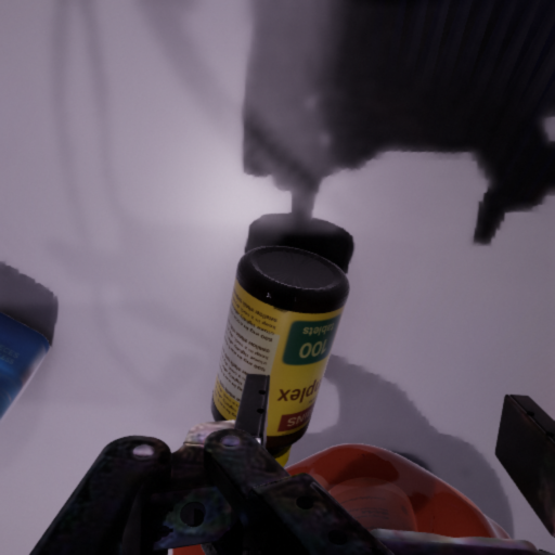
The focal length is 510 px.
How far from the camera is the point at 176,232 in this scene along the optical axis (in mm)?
241

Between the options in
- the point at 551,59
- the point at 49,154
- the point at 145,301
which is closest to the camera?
the point at 551,59

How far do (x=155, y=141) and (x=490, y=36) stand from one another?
143 millimetres

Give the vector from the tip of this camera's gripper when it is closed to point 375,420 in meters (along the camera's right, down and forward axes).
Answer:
(0.022, 0.039, 0.118)

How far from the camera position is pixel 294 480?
0.306 ft

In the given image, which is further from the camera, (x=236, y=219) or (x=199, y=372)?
(x=199, y=372)

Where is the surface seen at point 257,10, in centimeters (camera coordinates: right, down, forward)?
(-0.8, -10.4, 19.9)

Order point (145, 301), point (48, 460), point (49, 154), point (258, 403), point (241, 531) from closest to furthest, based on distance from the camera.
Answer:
point (241, 531) < point (258, 403) < point (49, 154) < point (145, 301) < point (48, 460)

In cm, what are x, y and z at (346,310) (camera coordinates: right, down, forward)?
(3.4, 1.7, 25.5)

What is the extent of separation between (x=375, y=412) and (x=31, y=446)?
0.204 metres

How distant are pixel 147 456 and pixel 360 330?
17.0cm

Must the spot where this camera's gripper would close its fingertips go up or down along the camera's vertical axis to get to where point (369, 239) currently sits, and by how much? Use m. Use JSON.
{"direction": "up", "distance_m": 0.059}

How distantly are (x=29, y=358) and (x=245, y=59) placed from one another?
17.3 cm

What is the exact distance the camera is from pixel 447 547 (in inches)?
3.47

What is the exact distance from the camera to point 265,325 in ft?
0.672

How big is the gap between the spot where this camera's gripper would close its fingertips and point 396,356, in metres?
0.104

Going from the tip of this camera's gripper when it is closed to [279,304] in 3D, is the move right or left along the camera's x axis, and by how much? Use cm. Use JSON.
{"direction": "left", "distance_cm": 3.2}

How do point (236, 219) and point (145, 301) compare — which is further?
point (145, 301)

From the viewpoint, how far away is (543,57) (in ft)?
0.662

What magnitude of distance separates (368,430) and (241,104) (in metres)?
0.188

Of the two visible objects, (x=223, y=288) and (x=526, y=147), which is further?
(x=223, y=288)

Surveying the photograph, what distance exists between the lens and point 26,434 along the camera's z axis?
0.301 m

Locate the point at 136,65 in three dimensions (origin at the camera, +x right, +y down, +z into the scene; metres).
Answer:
(-0.058, -0.087, 0.210)

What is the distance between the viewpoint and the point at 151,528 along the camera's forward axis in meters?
0.105

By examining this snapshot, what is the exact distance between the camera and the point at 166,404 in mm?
286

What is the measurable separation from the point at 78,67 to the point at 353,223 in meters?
0.135

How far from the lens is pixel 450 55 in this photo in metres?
0.203
